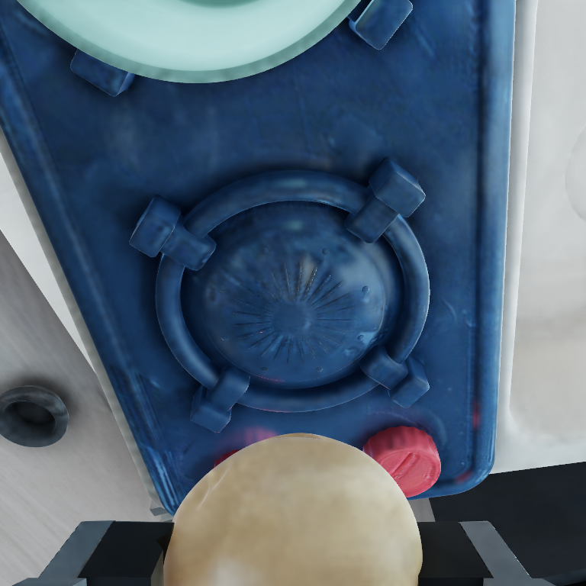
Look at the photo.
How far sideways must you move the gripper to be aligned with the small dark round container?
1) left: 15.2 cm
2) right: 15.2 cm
1
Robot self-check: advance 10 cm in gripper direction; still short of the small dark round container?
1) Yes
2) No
1
